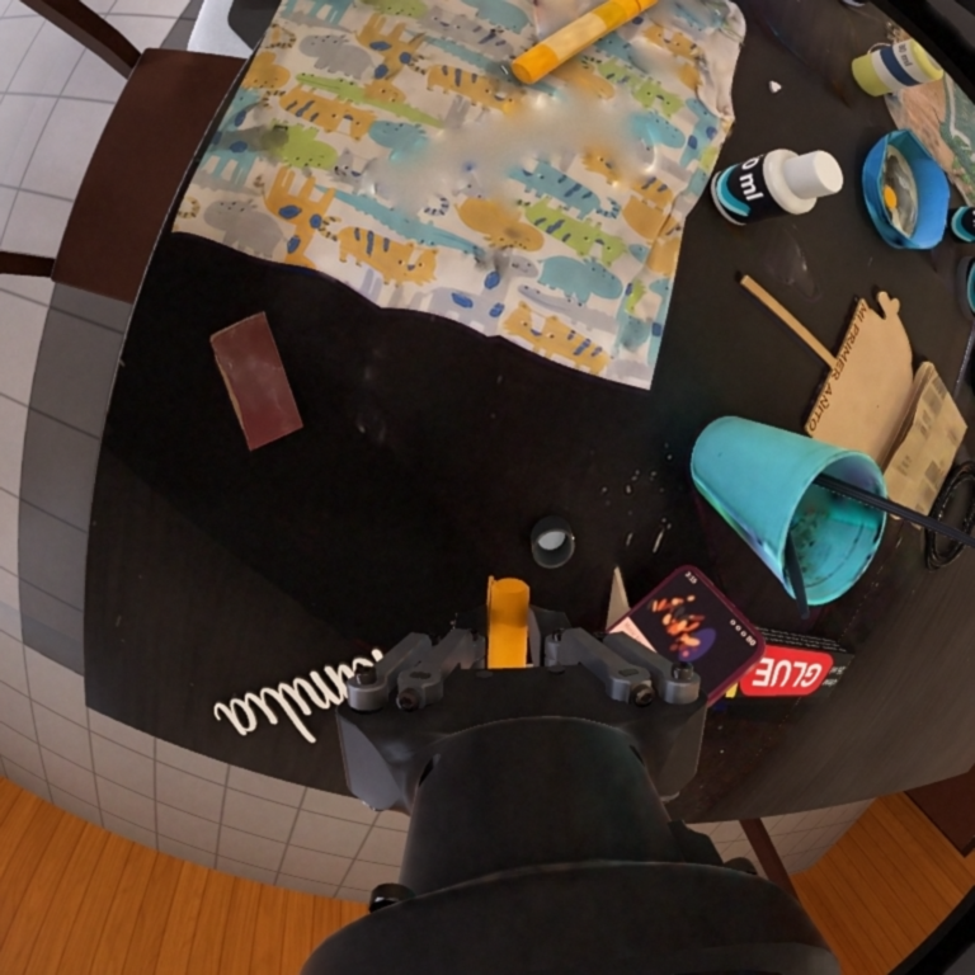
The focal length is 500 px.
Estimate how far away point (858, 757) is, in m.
0.46
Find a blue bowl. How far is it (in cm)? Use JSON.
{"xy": [915, 164], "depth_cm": 23.8}
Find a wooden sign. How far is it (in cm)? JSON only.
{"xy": [872, 351], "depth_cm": 28.6}
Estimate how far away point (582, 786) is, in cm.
6.4
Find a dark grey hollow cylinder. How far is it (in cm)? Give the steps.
Location: (554, 549)
Edges: (548, 516), (556, 567)
Span in pixels = √((556 - 548)² + (567 - 516)²) = 52 px
Physical span ≈ 2.9 cm
Depth = focal length · physical span / span in pixels = 500 · 2.9 / 52 = 27.9 cm
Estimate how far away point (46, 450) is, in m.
0.93
